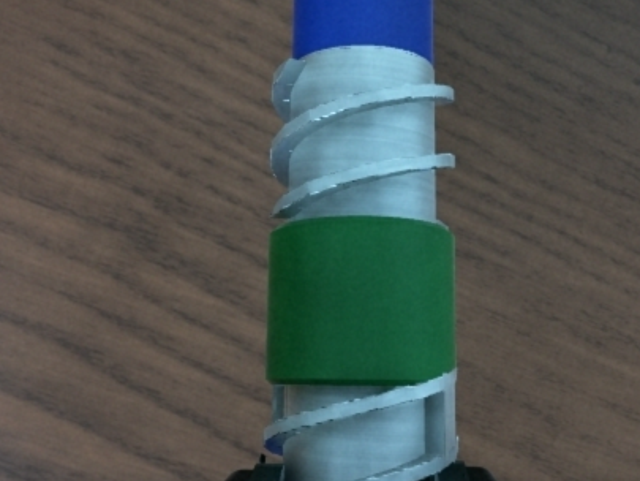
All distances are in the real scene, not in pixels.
As the crow flies, point (533, 462) to point (454, 214) is 3 inches.
Point (454, 214) and the stud @ (378, 344) differ in depth, and the closer of them is the stud @ (378, 344).
Along the camera's viewing axis, point (533, 462) is 10 inches out.
Seen from the camera, point (240, 136) lies at a depth of 9 inches.
